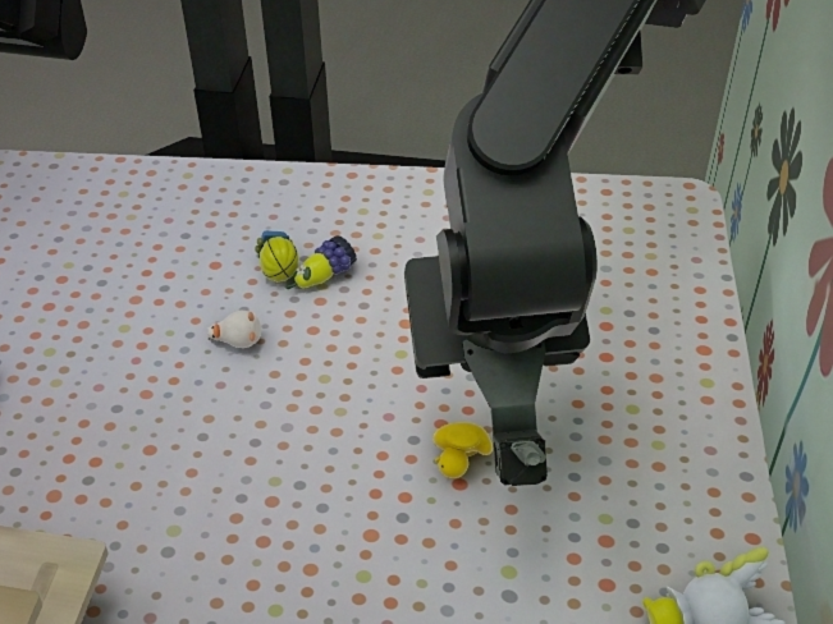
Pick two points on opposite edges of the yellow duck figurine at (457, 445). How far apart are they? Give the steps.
True size ≈ 3.8 cm
Opposite edges: (437, 462), (481, 427)
Size in the image = √((481 − 437)² + (462 − 427)²) = 56 px
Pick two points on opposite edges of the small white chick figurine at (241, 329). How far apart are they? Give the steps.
True size ≈ 4.1 cm
Opposite edges: (207, 329), (261, 329)
Size in the image = 261 − 207 = 54 px
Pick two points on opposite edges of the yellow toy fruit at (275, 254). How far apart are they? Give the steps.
True size ≈ 3.0 cm
Opposite edges: (259, 263), (294, 246)
Size in the image = √((294 − 259)² + (263 − 246)²) = 39 px
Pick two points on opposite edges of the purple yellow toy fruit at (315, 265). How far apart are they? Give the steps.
True size ≈ 5.1 cm
Opposite edges: (294, 277), (351, 247)
Size in the image = √((351 − 294)² + (277 − 247)²) = 64 px
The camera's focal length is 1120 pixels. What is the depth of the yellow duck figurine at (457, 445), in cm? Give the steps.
Distance from the camera = focal length × true size / size in the image = 1120 × 3.8 / 56 = 76.0 cm
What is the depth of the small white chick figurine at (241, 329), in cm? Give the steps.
Distance from the camera = focal length × true size / size in the image = 1120 × 4.1 / 54 = 85.0 cm
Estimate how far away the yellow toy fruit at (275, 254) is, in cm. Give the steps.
Distance from the camera = focal length × true size / size in the image = 1120 × 3.0 / 39 = 86.2 cm
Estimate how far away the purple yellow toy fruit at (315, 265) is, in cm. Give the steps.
Distance from the camera = focal length × true size / size in the image = 1120 × 5.1 / 64 = 89.2 cm
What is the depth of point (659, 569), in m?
0.686
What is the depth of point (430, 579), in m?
0.689
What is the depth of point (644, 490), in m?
0.727
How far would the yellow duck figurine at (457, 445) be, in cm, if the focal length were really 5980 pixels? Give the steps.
Distance from the camera = focal length × true size / size in the image = 5980 × 3.8 / 56 = 405.8 cm
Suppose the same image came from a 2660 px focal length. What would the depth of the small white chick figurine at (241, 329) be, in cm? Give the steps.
Distance from the camera = focal length × true size / size in the image = 2660 × 4.1 / 54 = 202.0 cm
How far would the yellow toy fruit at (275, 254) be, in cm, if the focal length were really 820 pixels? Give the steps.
Distance from the camera = focal length × true size / size in the image = 820 × 3.0 / 39 = 63.1 cm
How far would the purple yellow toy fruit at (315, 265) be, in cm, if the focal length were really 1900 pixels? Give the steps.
Distance from the camera = focal length × true size / size in the image = 1900 × 5.1 / 64 = 151.4 cm
